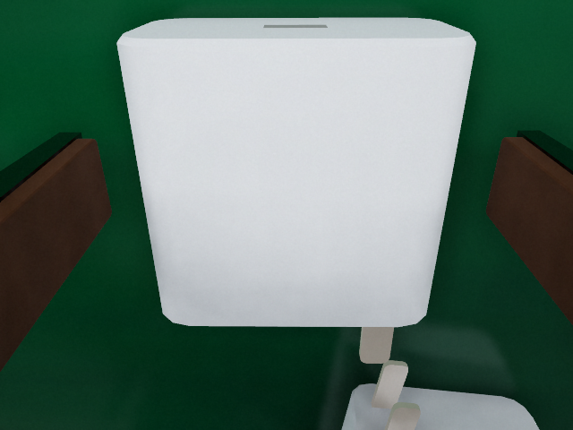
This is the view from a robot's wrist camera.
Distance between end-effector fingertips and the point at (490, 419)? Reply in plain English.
From the end effector fingertips to the point at (490, 419) it is 3.6 in.
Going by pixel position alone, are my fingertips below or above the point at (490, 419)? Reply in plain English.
In the photo, the fingertips are above the point at (490, 419).
